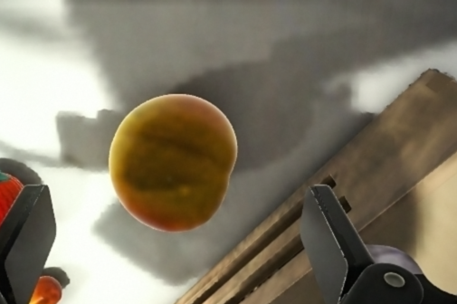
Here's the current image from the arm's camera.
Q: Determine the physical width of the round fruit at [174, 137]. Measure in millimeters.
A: Approximately 51 mm.
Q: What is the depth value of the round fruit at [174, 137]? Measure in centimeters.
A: Close to 15.5 cm.
